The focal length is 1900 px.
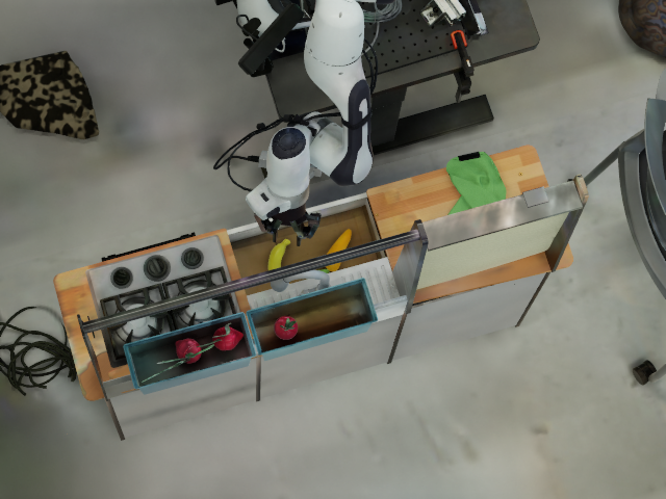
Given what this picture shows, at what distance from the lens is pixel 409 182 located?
167.09 inches

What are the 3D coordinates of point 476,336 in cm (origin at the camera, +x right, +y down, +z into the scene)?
(35.5, 21.6, 471.6)

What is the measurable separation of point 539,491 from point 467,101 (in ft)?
3.316

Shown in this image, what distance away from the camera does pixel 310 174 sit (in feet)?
12.968

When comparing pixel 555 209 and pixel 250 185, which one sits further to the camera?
pixel 250 185

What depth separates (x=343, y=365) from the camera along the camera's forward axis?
4569mm

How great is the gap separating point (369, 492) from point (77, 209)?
102.1 cm

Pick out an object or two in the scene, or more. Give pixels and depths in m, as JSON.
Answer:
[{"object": "teal planter box", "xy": [351, 297], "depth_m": 4.059}, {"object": "yellow banana", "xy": [275, 263], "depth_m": 4.241}, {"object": "red radish", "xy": [189, 355], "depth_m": 3.924}]

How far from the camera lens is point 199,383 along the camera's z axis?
4.266 metres

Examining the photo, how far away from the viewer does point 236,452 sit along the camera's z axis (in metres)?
4.641

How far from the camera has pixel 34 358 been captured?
15.361ft

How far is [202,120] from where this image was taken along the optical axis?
191.54 inches

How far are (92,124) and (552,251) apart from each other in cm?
131.2

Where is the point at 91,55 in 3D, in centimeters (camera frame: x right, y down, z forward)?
(-62.4, -50.0, 489.9)

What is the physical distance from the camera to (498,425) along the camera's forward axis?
4.686m

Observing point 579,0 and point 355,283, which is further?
point 579,0

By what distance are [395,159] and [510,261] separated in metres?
0.755

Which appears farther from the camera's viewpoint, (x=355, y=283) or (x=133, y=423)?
(x=133, y=423)
